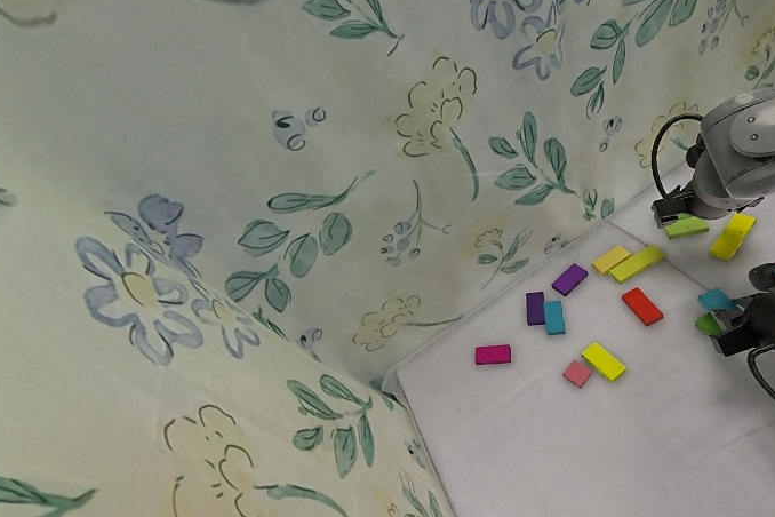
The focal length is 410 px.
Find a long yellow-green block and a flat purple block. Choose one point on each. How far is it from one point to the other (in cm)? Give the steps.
Long yellow-green block: at (639, 265), depth: about 70.7 cm
Flat purple block: at (570, 283), depth: about 73.7 cm
Offset across the image: about 11.1 cm
Depth offset = 73.7 - 70.7 = 3.0 cm
Total distance = sqrt(offset across the image^2 + depth offset^2) = sqrt(11.1^2 + 3.0^2) = 11.5 cm
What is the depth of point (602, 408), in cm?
60.5
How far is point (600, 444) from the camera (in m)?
0.58
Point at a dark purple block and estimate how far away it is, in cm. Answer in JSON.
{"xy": [535, 309], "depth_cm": 73.2}
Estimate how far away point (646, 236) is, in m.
0.75
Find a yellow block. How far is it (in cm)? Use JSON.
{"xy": [610, 372], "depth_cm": 61.9}
